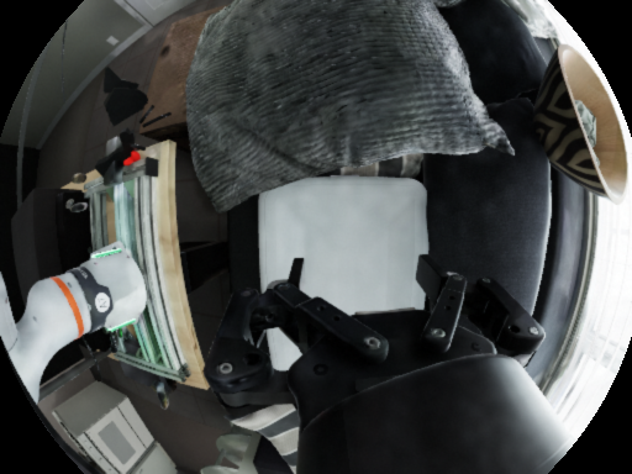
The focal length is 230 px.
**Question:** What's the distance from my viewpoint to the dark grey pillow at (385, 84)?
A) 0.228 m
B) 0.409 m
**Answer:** A

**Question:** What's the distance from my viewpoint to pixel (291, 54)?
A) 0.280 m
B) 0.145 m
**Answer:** A

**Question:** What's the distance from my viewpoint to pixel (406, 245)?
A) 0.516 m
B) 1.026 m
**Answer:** A

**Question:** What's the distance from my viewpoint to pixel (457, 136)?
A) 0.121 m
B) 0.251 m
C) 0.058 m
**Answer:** B

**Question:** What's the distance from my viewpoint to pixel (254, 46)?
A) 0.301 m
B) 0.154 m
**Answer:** A

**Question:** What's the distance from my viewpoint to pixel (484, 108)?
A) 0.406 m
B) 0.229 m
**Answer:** B

